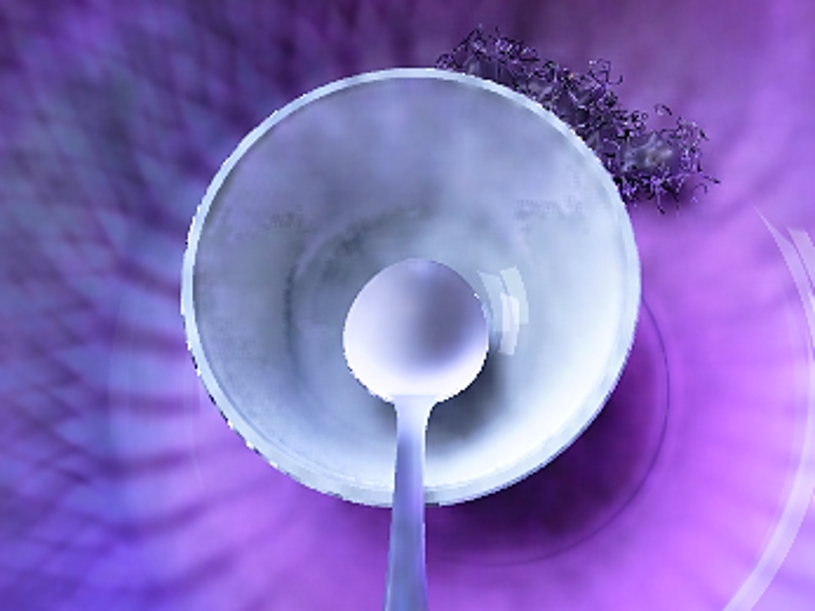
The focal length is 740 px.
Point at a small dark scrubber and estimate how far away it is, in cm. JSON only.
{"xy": [661, 163], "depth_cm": 20.9}
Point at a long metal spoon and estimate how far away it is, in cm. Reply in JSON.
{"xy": [440, 346], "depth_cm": 18.9}
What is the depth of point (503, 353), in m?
0.200
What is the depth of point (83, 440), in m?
0.187
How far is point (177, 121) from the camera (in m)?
0.206
